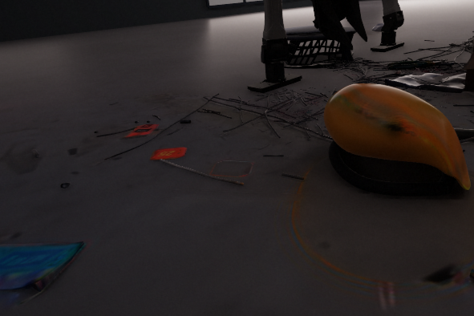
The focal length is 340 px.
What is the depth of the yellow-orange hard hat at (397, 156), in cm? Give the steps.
Real span ≈ 15.6 cm
Edges: (397, 88), (397, 195)
Span in pixels = 195 − 88 = 107 px
Distance from the camera = focal length × real span / span in pixels = 340 × 15.6 / 107 = 49.6 cm
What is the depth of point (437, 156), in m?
0.44
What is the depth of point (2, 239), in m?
0.48
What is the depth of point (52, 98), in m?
1.25
